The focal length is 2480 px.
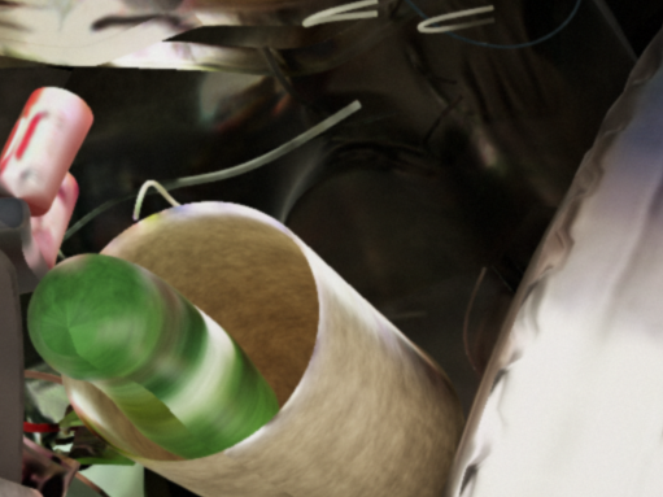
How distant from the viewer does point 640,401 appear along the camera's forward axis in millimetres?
764

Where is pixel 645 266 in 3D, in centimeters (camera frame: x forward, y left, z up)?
(78.6, -9.9, -0.6)

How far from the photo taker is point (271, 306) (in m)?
0.882

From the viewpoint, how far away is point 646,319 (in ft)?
2.547

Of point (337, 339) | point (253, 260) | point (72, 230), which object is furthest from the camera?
point (72, 230)

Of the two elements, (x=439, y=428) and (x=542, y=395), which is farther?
(x=439, y=428)

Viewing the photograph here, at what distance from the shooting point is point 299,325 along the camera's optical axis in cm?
90.5

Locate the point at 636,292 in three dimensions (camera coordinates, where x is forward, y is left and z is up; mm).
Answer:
(782, -96, -14)

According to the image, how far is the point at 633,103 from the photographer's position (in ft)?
2.720

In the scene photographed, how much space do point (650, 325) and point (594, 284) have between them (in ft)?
0.080

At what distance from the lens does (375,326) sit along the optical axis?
81.7 cm

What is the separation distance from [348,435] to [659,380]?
0.103 meters

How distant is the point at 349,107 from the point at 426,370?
26.8cm

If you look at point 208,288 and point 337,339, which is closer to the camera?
point 337,339

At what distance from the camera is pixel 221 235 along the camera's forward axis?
81.0 cm

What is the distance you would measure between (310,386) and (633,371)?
10.1 cm

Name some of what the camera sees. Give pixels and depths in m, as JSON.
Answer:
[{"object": "thin whitish-grey wire", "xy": [244, 169], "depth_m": 1.122}]

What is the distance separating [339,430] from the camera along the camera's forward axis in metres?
0.790
